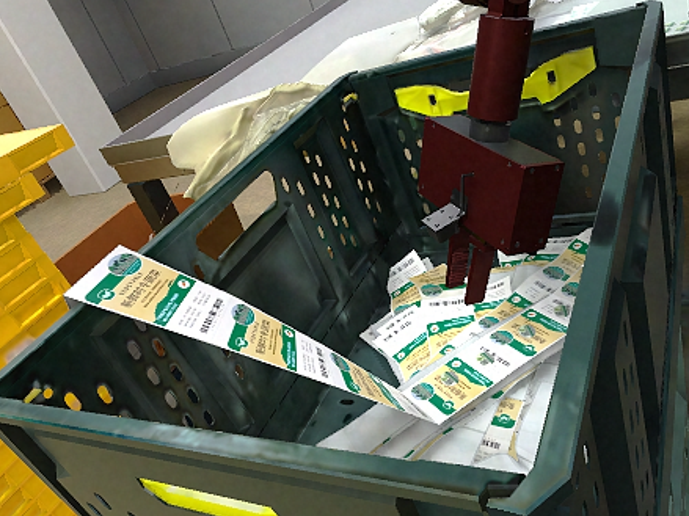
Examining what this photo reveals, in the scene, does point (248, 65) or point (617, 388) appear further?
point (248, 65)

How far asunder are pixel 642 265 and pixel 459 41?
86.3 centimetres

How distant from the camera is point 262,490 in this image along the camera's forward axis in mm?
279

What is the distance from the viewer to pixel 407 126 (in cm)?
81.1

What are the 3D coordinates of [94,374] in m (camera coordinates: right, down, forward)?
(-0.195, 0.092, 0.473)

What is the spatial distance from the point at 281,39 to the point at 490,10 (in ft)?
4.677

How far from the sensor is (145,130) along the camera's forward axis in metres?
1.351

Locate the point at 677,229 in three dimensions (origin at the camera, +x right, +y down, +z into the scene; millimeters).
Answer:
(374, -32, 647)

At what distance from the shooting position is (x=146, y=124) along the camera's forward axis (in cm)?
135.6

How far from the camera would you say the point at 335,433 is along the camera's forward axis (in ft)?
2.084

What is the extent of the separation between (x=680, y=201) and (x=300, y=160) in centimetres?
45.4

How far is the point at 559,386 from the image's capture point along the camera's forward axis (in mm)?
229

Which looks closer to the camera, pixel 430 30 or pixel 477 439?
pixel 477 439

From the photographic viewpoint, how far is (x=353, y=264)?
81.0 cm

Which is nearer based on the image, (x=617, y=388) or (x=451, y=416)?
(x=617, y=388)

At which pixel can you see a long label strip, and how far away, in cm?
[174,301], 50.4 cm

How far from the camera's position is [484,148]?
0.523 metres

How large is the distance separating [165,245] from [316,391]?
274 millimetres
